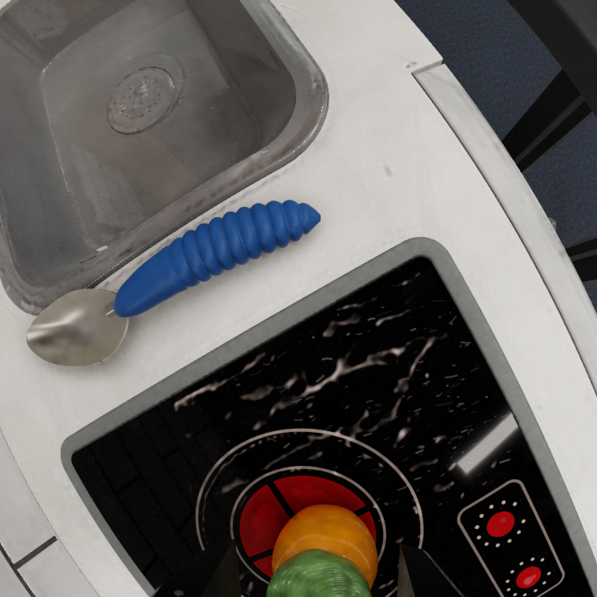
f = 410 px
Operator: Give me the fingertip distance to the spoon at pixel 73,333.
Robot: ~0.142 meters
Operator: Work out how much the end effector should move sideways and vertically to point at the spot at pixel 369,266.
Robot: 0.019 meters to the right, 0.108 meters up
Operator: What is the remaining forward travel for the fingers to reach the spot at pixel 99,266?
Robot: ~0.029 meters
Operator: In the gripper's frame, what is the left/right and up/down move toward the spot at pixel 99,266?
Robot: 0.096 meters to the left, 0.110 meters up
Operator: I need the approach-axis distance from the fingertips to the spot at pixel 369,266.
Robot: ~0.031 meters
